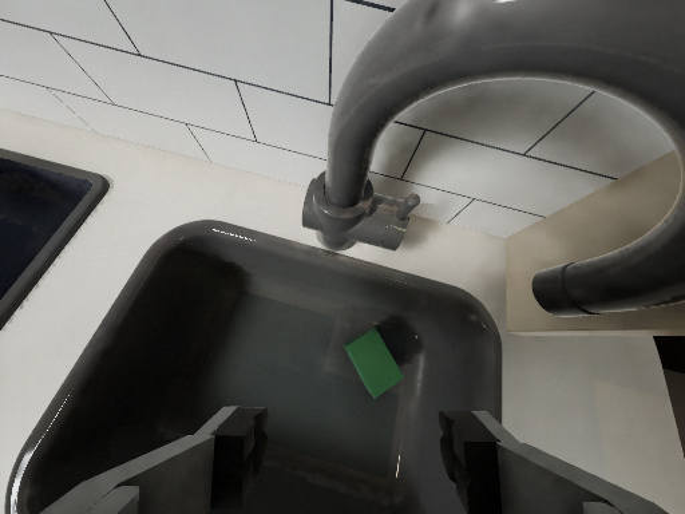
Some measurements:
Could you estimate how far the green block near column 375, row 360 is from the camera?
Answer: Around 158mm
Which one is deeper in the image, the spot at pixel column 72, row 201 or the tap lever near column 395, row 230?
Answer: The spot at pixel column 72, row 201
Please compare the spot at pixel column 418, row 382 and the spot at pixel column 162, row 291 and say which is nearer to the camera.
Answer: The spot at pixel column 162, row 291
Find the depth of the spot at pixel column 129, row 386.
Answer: Around 140mm
